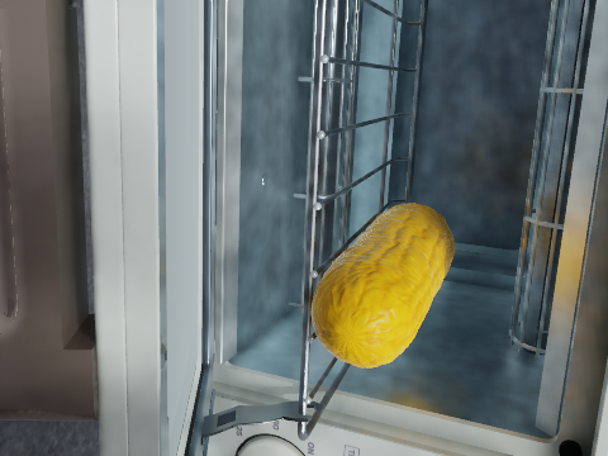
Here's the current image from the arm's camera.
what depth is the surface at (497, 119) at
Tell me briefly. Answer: Around 0.424m.
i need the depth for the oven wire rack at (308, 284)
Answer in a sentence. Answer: The oven wire rack at (308, 284) sits about 0.212m away.
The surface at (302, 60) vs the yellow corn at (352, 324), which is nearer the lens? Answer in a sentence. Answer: The yellow corn at (352, 324) sits closer.
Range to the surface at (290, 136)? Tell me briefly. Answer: 0.329m, roughly.
